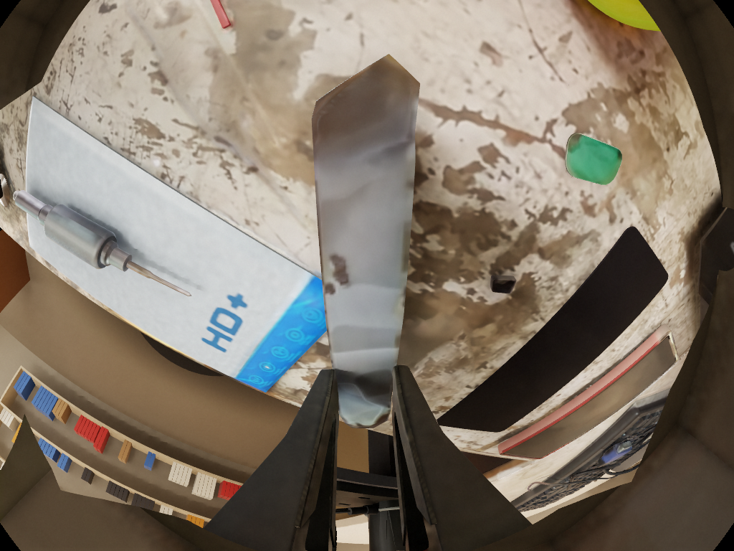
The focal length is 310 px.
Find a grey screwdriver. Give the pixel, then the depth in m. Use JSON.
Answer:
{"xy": [89, 236], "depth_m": 0.085}

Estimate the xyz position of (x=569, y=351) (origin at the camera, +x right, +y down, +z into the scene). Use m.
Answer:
(0.120, 0.045, 0.150)

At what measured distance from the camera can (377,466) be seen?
0.312m

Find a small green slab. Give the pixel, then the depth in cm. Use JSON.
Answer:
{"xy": [585, 161], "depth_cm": 8.7}

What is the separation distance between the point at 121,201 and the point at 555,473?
55.4cm

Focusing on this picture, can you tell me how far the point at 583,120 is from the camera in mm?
80

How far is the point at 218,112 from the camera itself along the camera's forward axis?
80mm

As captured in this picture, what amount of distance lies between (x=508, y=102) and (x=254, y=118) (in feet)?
0.265

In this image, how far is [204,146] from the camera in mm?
86

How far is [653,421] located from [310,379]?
398 mm

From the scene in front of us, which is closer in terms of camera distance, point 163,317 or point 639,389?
point 163,317

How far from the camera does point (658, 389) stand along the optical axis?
0.709 feet

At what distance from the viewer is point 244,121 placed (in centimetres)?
8.2

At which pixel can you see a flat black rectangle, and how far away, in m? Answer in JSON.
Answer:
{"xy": [623, 298], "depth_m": 0.128}

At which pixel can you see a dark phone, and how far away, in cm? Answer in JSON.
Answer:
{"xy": [593, 407], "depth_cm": 18.6}

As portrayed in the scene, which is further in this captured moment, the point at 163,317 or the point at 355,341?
the point at 163,317

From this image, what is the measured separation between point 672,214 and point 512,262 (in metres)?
0.104

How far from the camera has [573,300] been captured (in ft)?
0.414

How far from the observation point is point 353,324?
8.6cm

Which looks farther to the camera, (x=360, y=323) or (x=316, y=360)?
(x=316, y=360)

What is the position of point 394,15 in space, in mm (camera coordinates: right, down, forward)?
(8, -75, 65)

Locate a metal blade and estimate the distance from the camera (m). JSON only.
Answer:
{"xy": [364, 272], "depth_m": 0.076}
